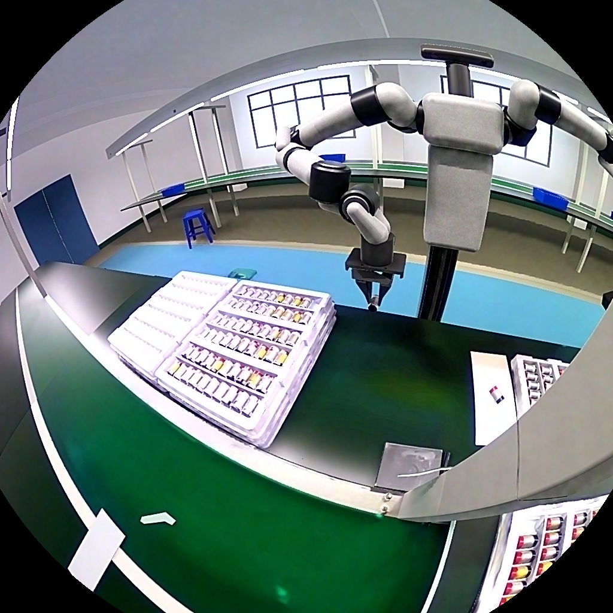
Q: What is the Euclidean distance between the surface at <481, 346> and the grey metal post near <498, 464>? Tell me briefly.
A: 48cm or so.
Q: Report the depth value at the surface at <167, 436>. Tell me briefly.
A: 39cm.
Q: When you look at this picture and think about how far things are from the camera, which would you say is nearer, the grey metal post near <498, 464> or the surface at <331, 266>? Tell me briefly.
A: I'd say the grey metal post near <498, 464>.
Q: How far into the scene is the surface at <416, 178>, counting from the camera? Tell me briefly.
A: Estimated at 182cm.
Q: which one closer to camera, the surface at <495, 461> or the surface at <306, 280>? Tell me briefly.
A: The surface at <495, 461> is nearer.
